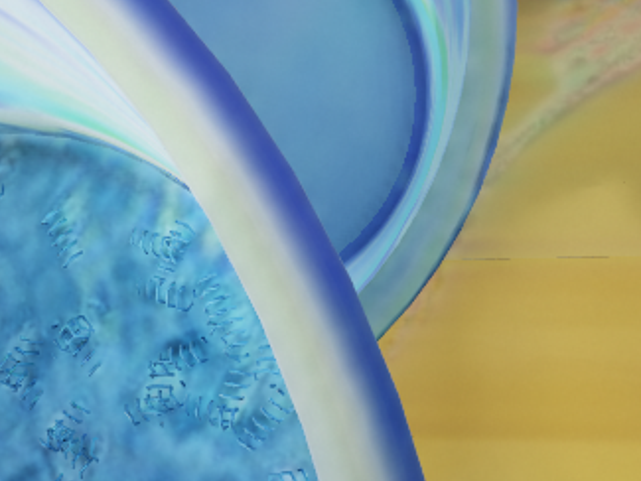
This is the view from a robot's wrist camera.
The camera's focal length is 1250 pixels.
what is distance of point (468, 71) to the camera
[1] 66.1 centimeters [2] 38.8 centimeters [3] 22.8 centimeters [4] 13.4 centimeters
3

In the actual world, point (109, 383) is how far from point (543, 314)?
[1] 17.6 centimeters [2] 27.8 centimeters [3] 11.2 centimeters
1

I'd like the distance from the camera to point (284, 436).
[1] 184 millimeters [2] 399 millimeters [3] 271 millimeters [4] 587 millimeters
1

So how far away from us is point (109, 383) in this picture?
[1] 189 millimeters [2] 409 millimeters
1

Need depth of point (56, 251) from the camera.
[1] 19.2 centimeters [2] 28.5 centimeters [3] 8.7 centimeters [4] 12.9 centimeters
1

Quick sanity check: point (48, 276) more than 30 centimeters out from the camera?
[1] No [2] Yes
1

